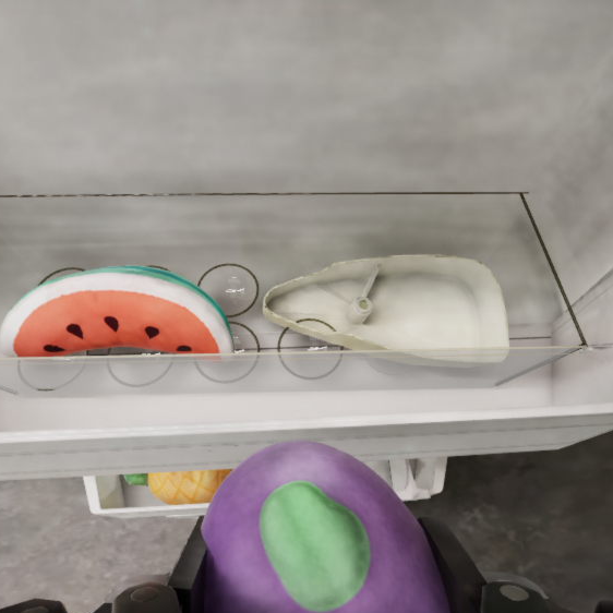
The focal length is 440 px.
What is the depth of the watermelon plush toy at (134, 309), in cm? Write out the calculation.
Physical span ~ 11.6 cm
Opposite edges: (7, 312), (221, 308)
Span in pixels = sqrt((221 - 7)**2 + (312 - 308)**2) = 214 px
Depth = focal length * physical span / span in pixels = 440 * 11.6 / 214 = 23.9 cm
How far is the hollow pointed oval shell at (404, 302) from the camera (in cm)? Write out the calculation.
Physical span ~ 15.2 cm
Opposite edges: (262, 305), (503, 300)
Span in pixels = sqrt((503 - 262)**2 + (305 - 300)**2) = 241 px
Depth = focal length * physical span / span in pixels = 440 * 15.2 / 241 = 27.8 cm
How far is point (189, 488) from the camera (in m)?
0.488
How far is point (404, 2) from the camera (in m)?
0.202
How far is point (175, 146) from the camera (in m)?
0.264
